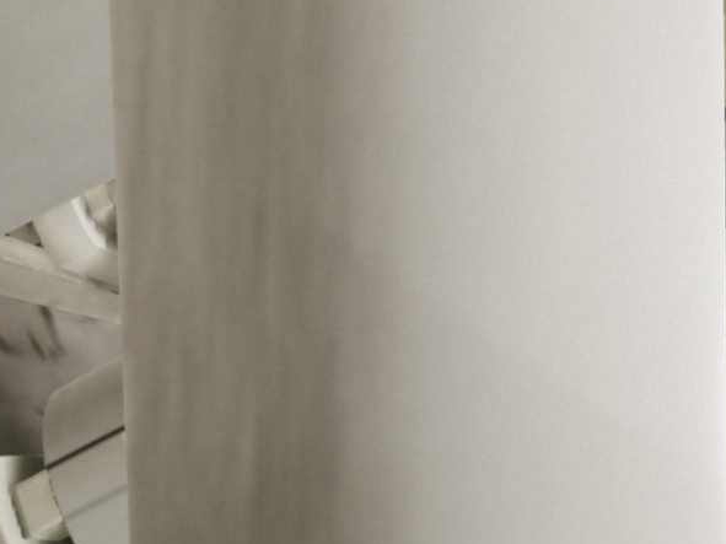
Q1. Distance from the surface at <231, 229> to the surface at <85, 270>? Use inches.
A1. 12.1 in

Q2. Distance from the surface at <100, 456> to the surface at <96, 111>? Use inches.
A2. 3.4 in

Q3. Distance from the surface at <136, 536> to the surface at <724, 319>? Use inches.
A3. 2.8 in

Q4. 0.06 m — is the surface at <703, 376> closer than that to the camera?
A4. nope

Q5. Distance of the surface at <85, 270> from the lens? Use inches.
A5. 15.0 in

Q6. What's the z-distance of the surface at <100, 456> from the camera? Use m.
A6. 0.240 m

